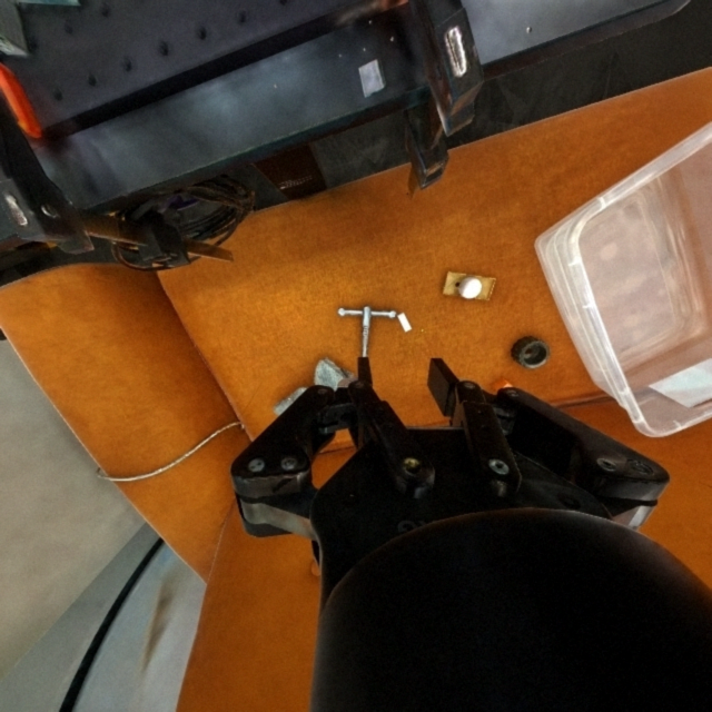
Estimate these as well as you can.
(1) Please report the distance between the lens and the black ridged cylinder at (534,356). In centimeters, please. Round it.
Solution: 50
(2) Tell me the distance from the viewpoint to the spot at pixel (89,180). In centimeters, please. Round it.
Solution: 18
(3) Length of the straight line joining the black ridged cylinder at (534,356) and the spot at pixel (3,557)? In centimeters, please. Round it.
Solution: 96
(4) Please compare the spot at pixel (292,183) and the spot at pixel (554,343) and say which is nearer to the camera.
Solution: spot at pixel (292,183)
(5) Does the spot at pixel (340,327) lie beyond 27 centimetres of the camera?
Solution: yes
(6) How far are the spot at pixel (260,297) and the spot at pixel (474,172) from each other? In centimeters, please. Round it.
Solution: 44
